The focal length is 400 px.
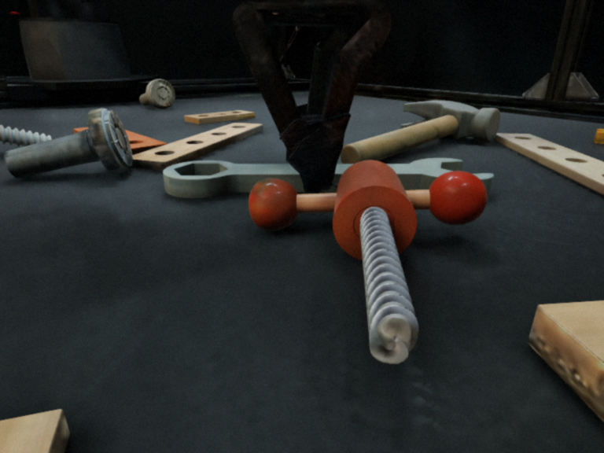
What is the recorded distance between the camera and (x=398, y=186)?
129 mm

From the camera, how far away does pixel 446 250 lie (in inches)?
5.61

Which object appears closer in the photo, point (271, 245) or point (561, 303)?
point (561, 303)

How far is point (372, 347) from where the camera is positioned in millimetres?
74

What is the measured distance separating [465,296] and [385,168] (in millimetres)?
54

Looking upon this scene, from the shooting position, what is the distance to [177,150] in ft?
0.858

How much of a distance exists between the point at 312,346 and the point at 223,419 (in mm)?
27

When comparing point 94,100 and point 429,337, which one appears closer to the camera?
point 429,337

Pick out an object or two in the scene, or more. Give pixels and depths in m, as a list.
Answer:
- wooden handled hammer [467, 119]: 0.317 m
- long wooden strip [183, 146]: 0.273 m
- grey bolt [108, 135]: 0.209 m
- light wooden flat strip [583, 163]: 0.235 m
- short strip [202, 117]: 0.399 m

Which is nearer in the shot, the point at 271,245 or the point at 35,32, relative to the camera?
the point at 271,245

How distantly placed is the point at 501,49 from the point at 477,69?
3.8 cm

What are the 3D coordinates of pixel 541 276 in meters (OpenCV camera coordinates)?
(0.075, 0.016, 0.126)

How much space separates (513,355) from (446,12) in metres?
0.603

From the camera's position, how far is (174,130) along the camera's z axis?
369 mm

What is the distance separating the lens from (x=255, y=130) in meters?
0.352

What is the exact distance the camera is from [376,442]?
71mm

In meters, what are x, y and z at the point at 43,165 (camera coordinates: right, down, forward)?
(-0.138, -0.033, 0.215)

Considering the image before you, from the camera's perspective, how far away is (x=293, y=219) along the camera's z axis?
0.151 metres
